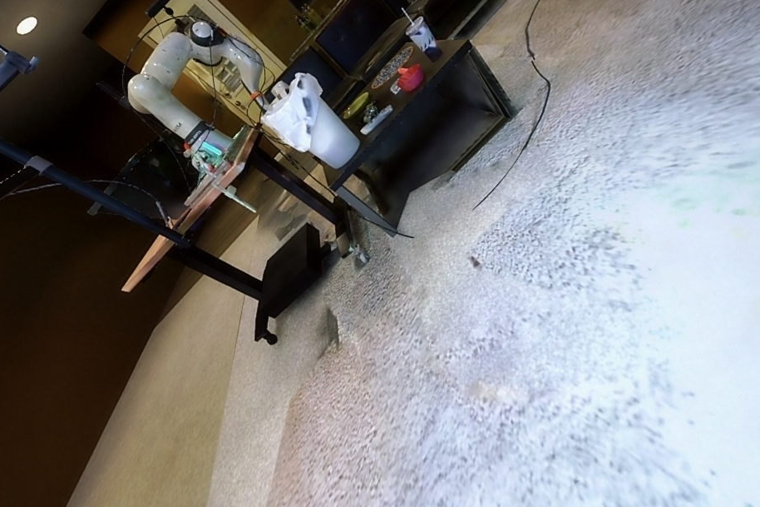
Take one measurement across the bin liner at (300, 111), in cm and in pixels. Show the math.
Actual size ≈ 24.9 cm
Endpoints: (280, 138), (320, 87)
Size in pixels = √((320 − 280)² + (138 − 87)²) = 65 px
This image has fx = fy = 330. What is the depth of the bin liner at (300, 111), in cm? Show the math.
Depth = focal length × actual size / size in pixels = 330 × 24.9 / 65 = 126.4 cm
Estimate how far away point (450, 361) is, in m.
0.92
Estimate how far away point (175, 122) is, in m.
1.30
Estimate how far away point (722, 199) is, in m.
0.71
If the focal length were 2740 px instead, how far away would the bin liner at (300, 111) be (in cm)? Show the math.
Depth = focal length × actual size / size in pixels = 2740 × 24.9 / 65 = 1049.6 cm
